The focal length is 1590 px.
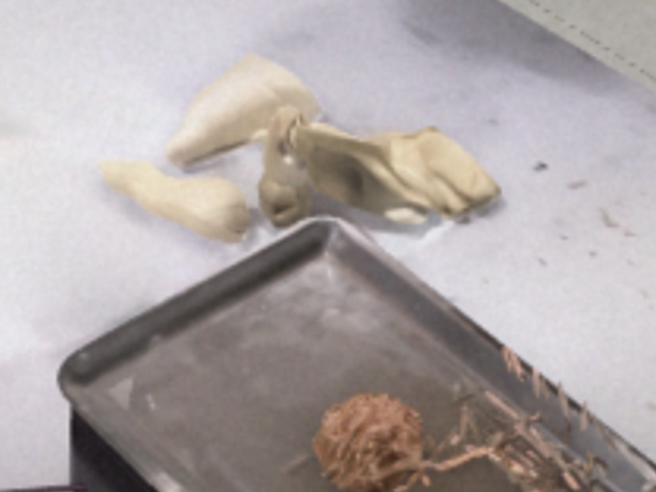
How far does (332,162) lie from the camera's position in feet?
4.09

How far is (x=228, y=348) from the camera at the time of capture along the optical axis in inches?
41.09

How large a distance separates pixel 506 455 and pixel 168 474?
8.08 inches

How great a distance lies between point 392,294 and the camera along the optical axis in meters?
1.07

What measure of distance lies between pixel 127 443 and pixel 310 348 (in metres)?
0.14

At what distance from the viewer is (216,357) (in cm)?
103.8

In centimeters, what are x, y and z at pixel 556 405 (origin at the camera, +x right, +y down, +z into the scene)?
(14.4, 10.1, 99.9)

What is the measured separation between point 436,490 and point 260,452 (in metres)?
0.11

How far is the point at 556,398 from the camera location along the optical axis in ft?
3.28

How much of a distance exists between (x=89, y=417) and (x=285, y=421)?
0.388 ft

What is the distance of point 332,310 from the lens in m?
1.07

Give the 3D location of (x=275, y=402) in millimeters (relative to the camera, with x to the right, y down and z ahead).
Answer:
(-32, 99, 1012)

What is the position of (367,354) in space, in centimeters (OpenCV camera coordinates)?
(2.6, 7.1, 104.2)

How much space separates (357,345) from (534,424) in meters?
0.13

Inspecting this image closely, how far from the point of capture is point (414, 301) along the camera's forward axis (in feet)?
3.49

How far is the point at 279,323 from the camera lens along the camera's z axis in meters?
1.06

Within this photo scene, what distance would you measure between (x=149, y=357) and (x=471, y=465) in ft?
0.72

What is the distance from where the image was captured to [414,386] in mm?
1024
